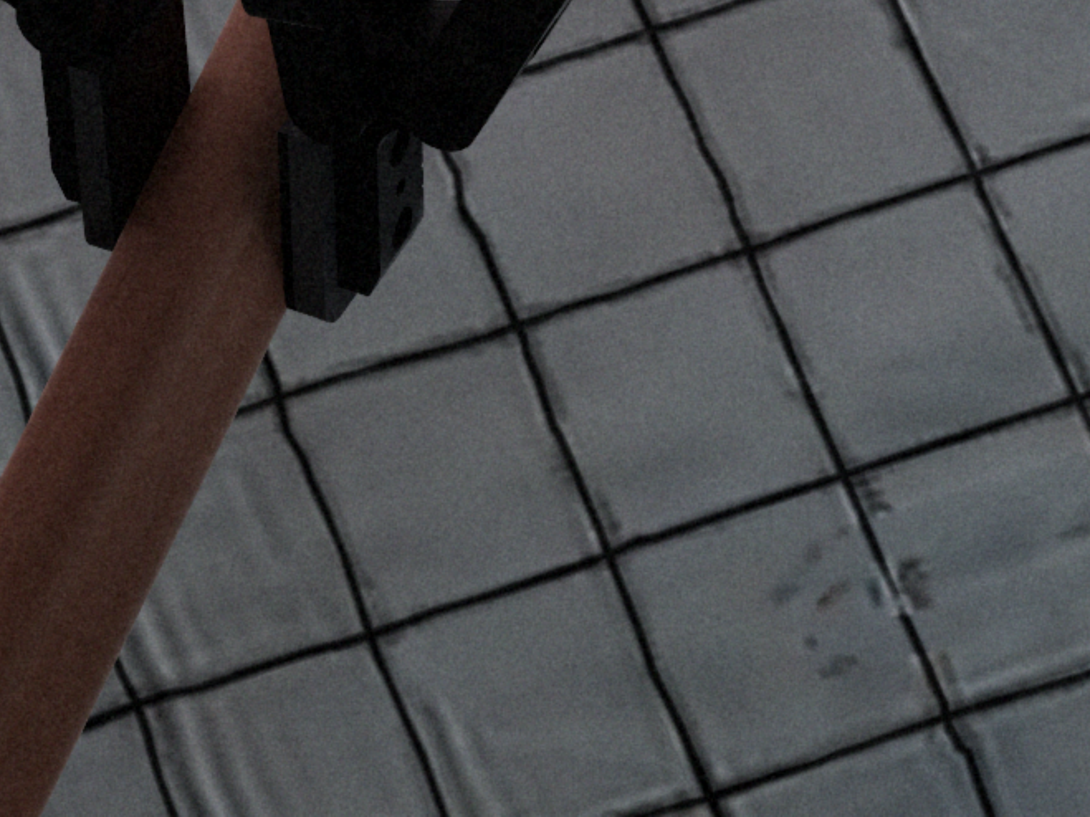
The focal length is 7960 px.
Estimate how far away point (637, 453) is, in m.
1.237
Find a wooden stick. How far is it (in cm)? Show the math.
Position in the image: (85, 437)
Opposite edges: (36, 406), (199, 486)
Size in pixels = √((199 − 36)² + (486 − 406)²) = 182 px
True size ≈ 2.6 cm
Depth = focal length × true size / size in pixels = 7960 × 2.6 / 182 = 113.7 cm
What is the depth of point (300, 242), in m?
1.131
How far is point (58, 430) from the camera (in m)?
1.122
